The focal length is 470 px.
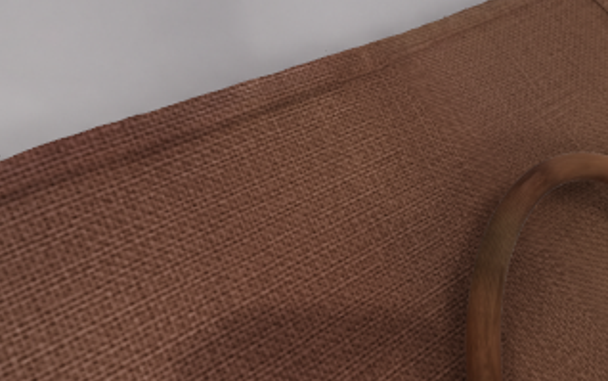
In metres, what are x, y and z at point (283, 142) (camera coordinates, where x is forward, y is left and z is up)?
(0.204, 0.006, 0.021)

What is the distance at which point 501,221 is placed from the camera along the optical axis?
0.184 m

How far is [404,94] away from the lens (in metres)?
0.228

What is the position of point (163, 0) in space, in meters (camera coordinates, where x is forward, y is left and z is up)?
(0.248, 0.069, 0.099)

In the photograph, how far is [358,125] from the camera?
217 millimetres

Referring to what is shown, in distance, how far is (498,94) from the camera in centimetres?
23.7

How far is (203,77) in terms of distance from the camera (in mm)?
243

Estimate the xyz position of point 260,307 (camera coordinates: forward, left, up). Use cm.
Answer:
(18.6, 1.4, -4.4)

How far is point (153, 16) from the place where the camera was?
24.5cm

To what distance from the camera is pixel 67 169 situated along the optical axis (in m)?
0.174

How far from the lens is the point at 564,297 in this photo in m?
0.212

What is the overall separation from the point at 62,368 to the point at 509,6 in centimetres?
27.2

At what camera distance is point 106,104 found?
9.09 inches
